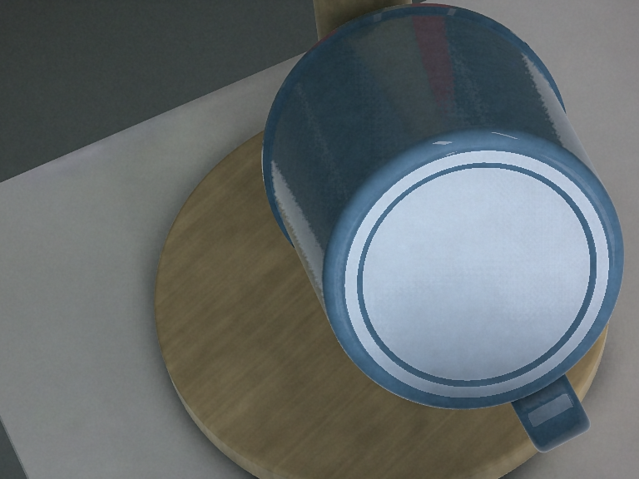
distance from camera to the blue cup at x=448, y=292 ... 44.8 cm
farther of pixel x=116, y=82 and pixel x=376, y=88 ... Pixel x=116, y=82
depth of pixel x=96, y=140 ... 157.5 cm
depth of pixel x=29, y=293 ... 63.5 cm
estimated depth of pixel x=171, y=213 ... 64.5 cm
depth of pixel x=239, y=95 ... 66.4 cm
pixel x=126, y=222 depth estimate ... 64.5 cm
dist pixel x=239, y=95 to the blue cup at x=448, y=292 ... 22.6 cm
